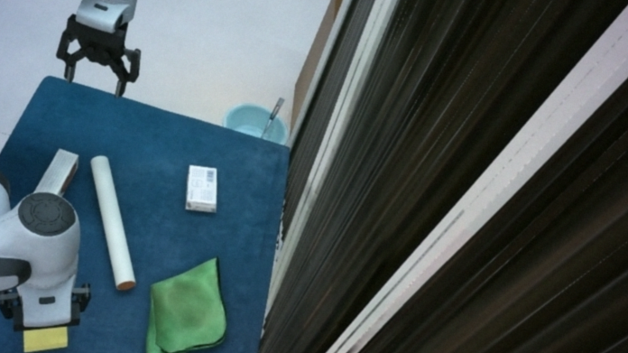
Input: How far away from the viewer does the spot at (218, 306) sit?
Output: I'd say 1.27 m.
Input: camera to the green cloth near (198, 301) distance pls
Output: 1.27 m from the camera.
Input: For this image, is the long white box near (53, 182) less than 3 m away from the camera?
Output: yes
